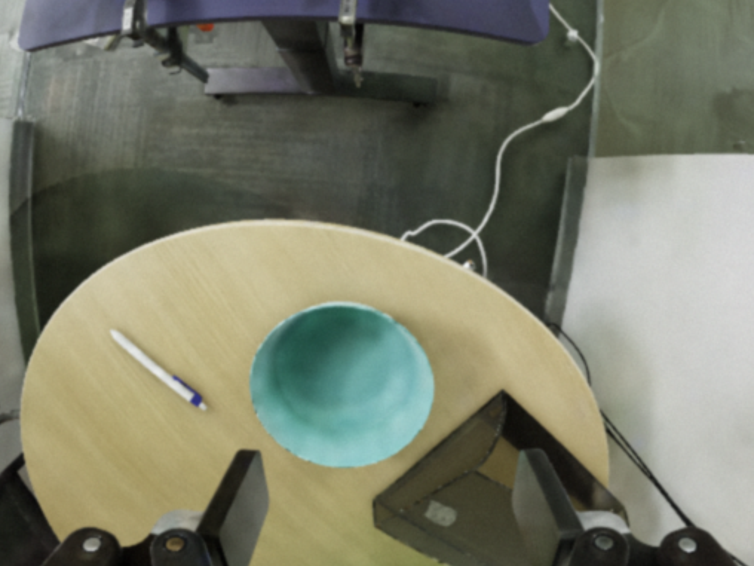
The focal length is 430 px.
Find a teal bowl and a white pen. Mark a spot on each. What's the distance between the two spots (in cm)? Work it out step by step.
Teal bowl: at (306, 394), depth ≈ 43.9 cm
White pen: at (169, 379), depth ≈ 42.7 cm
Offset across the image ≈ 15.7 cm
Depth offset = 43.9 - 42.7 = 1.2 cm
Distance = sqrt(offset across the image^2 + depth offset^2) = sqrt(15.7^2 + 1.2^2) = 15.7 cm
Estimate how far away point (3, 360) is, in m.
0.955
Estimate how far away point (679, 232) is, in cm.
68.0
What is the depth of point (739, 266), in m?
0.522
